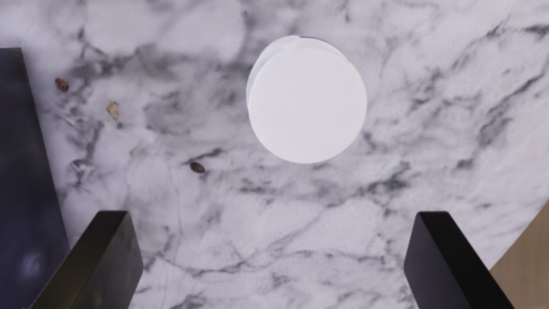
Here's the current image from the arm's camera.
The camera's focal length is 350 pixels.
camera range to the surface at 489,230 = 26.6 cm
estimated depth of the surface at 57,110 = 23.3 cm
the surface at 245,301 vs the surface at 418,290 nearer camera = the surface at 418,290
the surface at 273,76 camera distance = 13.2 cm
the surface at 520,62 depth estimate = 22.5 cm
